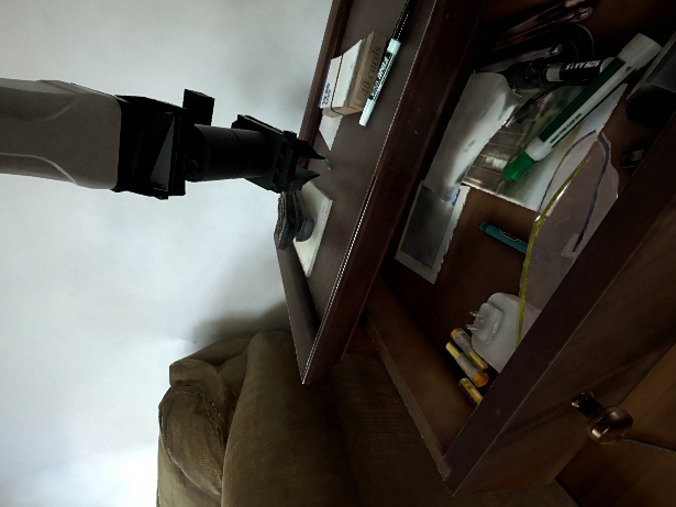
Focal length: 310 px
Q: the battery at pixel <461, 338> vs the grey picture card at pixel <421, 255>, which is further away
A: Looks like the grey picture card.
Q: What's the distance from my viewpoint to the point at <14, 388>?
A: Close to 0.750 m.
Q: How do the notepad at pixel <355, 84> and the point at <14, 171> compare, which is closer to the camera?
A: I'd say the point at <14, 171>.
Q: Measure how far the battery at pixel <461, 338> and the grey picture card at pixel <421, 255> are from each other.
A: Just about 0.127 m.
